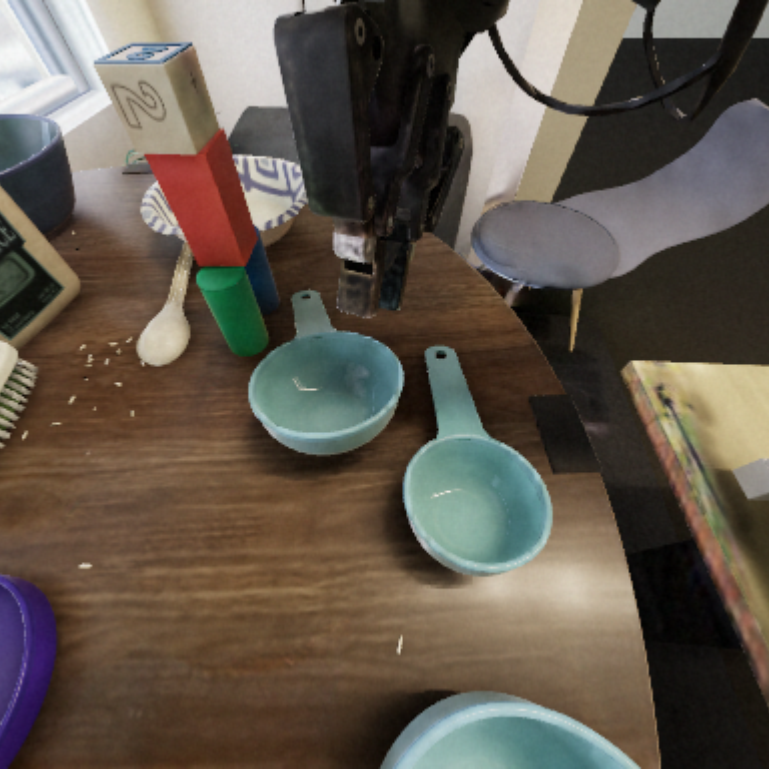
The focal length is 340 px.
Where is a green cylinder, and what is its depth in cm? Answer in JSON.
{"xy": [225, 293], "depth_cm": 19.4}
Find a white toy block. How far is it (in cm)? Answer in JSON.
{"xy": [171, 113], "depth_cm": 13.9}
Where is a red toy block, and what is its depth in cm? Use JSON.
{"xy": [203, 193], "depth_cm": 16.7}
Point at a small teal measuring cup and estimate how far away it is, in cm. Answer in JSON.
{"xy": [475, 531], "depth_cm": 16.5}
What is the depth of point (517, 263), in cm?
119.8
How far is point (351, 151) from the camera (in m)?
0.116
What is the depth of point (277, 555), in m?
0.167
